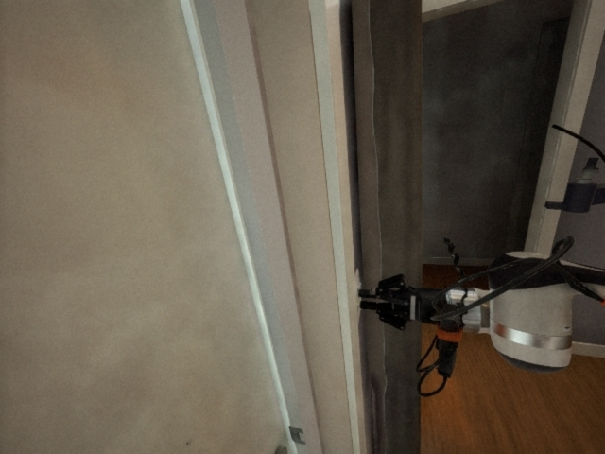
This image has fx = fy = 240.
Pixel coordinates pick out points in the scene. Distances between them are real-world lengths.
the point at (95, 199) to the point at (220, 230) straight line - 157mm.
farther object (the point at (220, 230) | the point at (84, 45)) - The point at (220, 230).
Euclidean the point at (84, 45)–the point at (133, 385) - 277mm.
